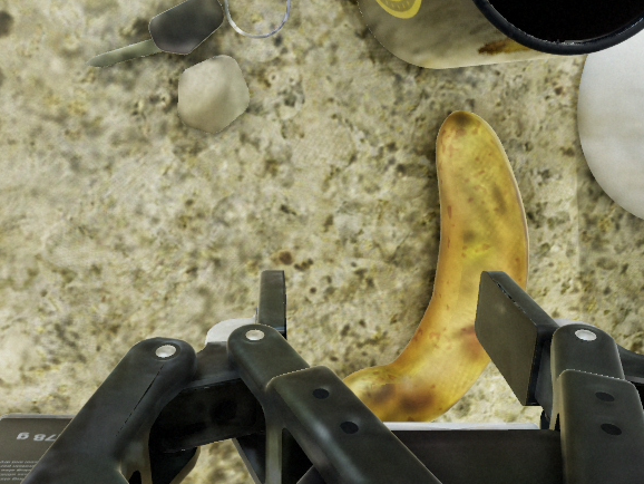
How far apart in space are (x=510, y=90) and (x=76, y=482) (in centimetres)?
25.8

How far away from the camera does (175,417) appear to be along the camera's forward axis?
0.112 meters

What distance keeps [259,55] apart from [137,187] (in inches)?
3.21

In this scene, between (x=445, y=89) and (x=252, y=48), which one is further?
(x=445, y=89)

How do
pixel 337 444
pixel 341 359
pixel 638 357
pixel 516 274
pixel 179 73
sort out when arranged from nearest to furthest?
pixel 337 444 → pixel 638 357 → pixel 179 73 → pixel 516 274 → pixel 341 359

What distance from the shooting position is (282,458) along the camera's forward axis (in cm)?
9.8

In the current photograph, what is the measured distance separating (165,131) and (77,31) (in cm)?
5.5

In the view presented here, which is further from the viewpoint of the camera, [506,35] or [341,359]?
[341,359]

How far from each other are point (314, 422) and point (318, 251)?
190mm

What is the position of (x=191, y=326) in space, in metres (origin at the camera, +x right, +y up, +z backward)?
(-0.065, -0.041, -0.270)

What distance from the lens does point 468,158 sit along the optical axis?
25.2 centimetres

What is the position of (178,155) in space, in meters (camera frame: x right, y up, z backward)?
(-0.066, 0.039, -0.248)

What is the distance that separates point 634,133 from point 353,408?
0.723 ft

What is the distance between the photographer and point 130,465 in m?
0.090

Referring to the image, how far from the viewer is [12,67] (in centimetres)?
22.3

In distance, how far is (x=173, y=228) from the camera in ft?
0.839

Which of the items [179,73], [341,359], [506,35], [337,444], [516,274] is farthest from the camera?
[341,359]

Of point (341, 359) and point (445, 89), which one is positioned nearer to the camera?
point (445, 89)

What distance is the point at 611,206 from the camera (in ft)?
1.000

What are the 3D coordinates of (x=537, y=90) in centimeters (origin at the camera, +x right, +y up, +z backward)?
(10.6, 7.5, -27.9)

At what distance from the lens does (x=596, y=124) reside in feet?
0.893

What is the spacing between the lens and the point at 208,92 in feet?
0.785

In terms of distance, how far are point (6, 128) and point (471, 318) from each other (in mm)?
226
